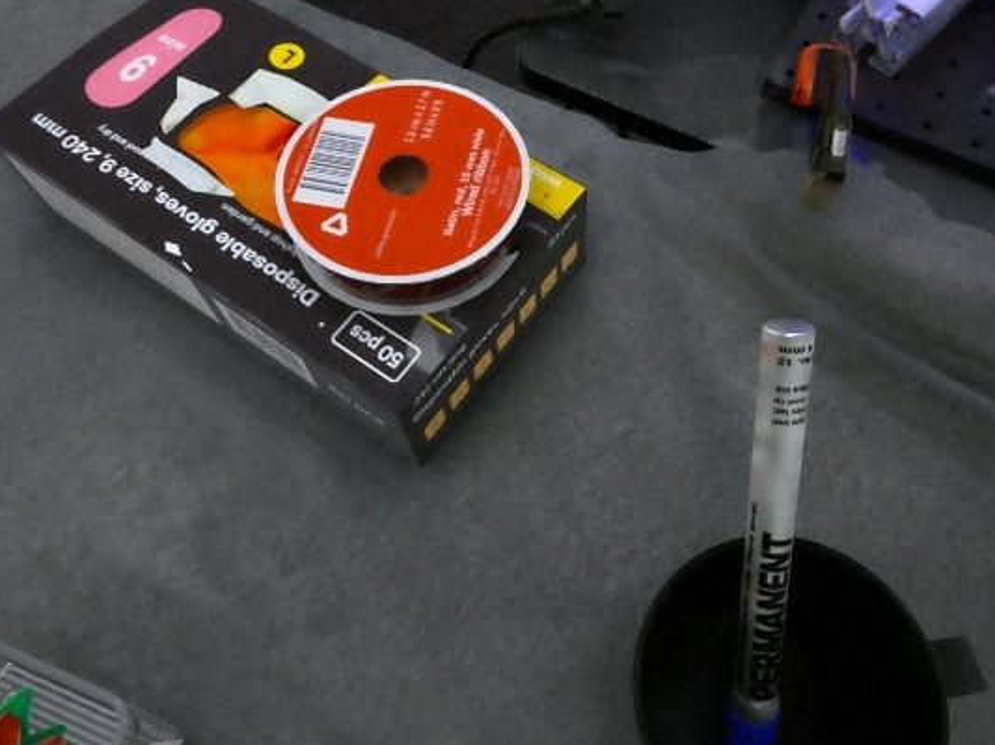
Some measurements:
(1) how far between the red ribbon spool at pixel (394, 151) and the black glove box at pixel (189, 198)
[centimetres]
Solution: 9.3 centimeters.
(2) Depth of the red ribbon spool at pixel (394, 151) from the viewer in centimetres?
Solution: 32.0 centimeters.
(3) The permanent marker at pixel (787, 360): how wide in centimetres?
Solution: 1.2 centimeters.
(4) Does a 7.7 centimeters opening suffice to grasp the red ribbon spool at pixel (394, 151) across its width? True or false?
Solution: False.
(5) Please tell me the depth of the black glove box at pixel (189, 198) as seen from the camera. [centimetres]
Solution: 33.7 centimeters.
